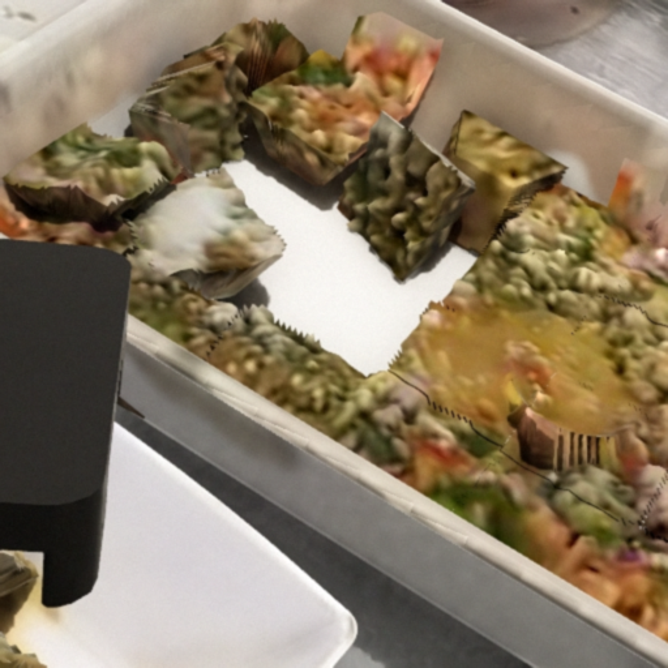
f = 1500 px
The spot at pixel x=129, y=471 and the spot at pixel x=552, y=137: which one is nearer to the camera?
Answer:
spot at pixel x=129, y=471
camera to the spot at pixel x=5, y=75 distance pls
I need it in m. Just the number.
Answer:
0.423
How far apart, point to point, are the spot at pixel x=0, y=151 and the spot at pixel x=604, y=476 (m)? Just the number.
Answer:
0.192
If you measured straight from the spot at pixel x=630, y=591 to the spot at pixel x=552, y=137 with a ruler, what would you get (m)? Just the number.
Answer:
0.166
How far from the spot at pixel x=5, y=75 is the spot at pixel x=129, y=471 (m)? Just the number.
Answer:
0.134
